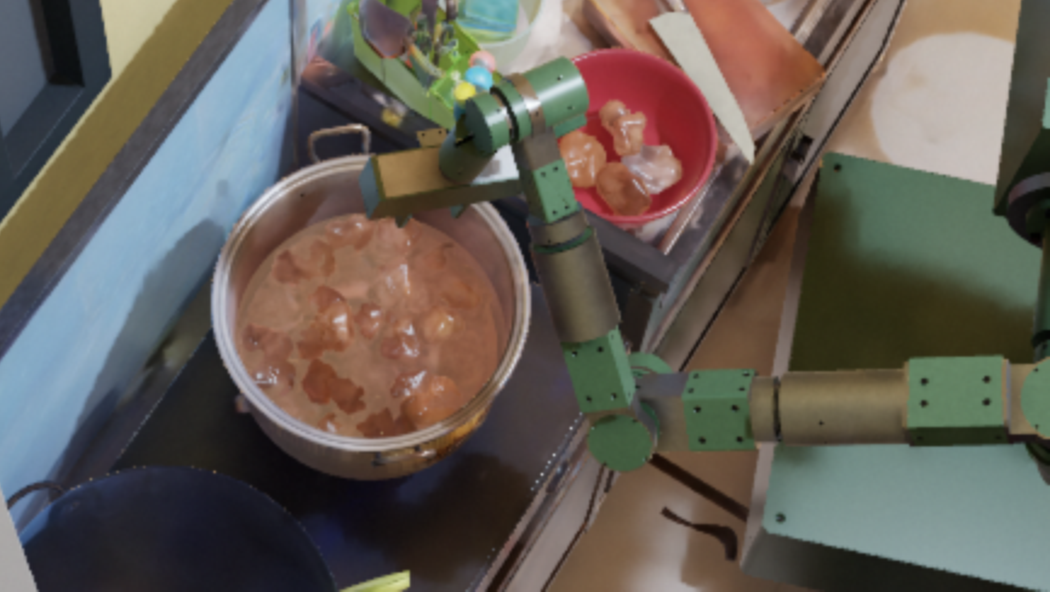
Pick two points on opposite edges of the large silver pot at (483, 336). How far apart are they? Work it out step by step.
True size ≈ 30.2 cm
Opposite edges: (230, 232), (496, 394)
Size in pixels = √((496 − 230)² + (394 − 232)²) = 311 px
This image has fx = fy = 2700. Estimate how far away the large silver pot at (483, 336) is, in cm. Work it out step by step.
Depth = focal length × true size / size in pixels = 2700 × 30.2 / 311 = 262.2 cm
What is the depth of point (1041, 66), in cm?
248.2
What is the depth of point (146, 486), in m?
2.607
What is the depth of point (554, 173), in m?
2.321
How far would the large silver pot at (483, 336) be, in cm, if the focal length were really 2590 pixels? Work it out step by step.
Depth = focal length × true size / size in pixels = 2590 × 30.2 / 311 = 251.5 cm
